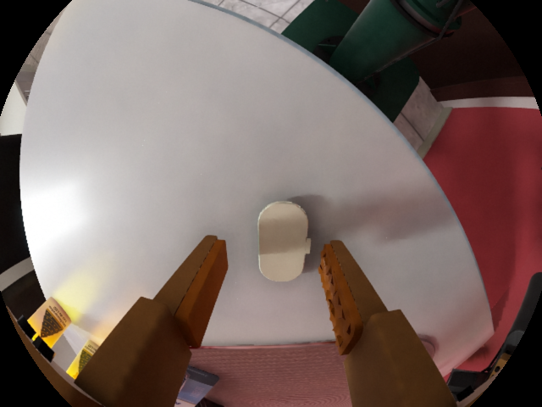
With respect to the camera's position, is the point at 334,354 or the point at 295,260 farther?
the point at 334,354

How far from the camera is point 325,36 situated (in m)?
0.479

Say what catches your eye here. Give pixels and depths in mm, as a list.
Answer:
- white battery cover [280, 241]: 71 mm

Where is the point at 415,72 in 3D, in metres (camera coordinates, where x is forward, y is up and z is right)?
(0.487, 0.503, 0.555)

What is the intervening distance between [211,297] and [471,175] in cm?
86.8

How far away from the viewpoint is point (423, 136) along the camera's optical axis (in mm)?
787

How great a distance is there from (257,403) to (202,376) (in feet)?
0.373

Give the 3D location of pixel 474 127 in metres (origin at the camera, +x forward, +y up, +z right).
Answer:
(0.478, 0.334, 0.898)

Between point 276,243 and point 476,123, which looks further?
point 476,123

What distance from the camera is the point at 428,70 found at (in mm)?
583

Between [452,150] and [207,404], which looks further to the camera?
[452,150]

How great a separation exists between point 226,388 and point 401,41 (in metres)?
0.554

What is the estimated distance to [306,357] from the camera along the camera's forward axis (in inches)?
4.03

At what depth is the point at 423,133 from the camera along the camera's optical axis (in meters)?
0.782

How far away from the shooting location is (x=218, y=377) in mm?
120

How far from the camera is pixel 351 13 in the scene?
43.2 centimetres

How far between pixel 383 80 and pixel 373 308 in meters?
0.761

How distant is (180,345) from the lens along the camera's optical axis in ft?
0.106
